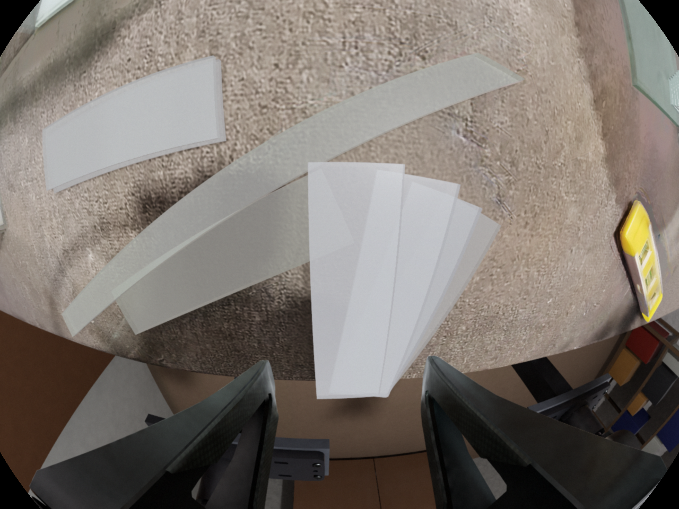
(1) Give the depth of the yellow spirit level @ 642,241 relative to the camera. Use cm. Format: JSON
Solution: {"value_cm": 13}
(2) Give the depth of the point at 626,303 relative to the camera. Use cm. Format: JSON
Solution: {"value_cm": 18}
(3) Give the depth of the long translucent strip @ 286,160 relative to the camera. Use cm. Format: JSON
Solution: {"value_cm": 12}
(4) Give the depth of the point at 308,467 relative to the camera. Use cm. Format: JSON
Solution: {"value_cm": 22}
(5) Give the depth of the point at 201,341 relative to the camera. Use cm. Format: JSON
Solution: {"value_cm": 16}
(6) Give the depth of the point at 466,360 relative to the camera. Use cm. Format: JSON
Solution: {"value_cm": 18}
